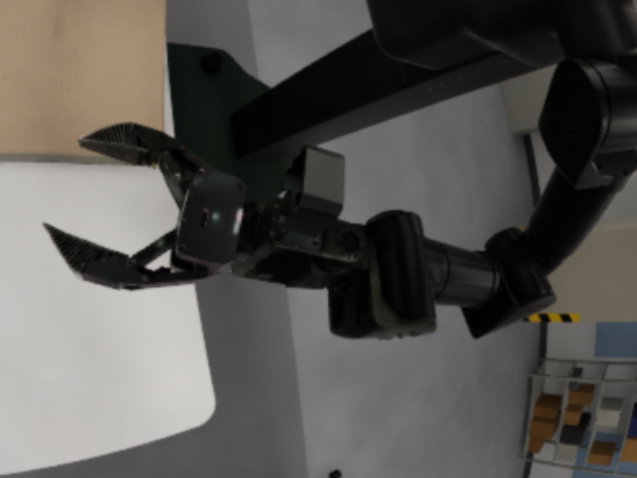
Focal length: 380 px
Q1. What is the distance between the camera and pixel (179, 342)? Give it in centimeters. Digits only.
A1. 50.4

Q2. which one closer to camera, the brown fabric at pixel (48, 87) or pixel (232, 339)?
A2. brown fabric at pixel (48, 87)

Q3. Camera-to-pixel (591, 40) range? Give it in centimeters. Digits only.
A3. 25.0

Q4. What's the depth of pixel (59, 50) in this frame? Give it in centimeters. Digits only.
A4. 38.1

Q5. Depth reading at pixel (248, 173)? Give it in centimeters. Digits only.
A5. 112.6

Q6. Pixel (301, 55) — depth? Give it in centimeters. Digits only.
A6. 172.8

